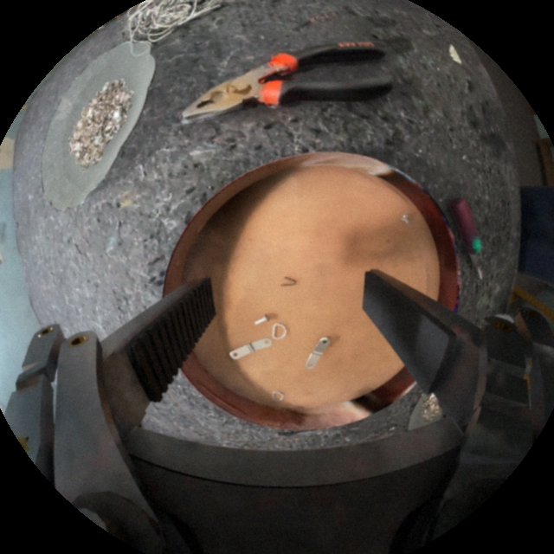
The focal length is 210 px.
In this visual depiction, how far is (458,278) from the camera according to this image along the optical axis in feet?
0.394

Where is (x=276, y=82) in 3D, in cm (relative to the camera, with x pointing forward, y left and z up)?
(9.9, 0.0, 13.0)

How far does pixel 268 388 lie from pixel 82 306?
0.766ft

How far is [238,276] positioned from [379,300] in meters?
0.100

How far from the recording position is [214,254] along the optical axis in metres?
0.147

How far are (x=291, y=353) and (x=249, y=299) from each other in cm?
5.7

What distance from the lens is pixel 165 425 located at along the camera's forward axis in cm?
21.6

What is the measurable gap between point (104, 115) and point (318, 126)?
205mm

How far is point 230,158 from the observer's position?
132mm

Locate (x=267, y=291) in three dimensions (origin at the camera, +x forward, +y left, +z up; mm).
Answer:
(153, 7, -10)

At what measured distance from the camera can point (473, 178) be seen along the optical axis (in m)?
0.124

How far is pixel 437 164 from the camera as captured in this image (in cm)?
12.5

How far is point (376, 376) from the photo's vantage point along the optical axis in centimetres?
17.2

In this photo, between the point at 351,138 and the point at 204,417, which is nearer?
the point at 351,138

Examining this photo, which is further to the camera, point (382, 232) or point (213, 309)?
point (382, 232)

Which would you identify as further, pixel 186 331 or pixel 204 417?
pixel 204 417

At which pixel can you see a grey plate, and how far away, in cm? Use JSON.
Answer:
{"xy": [63, 178], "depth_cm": 12.5}

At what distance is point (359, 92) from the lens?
0.100 m
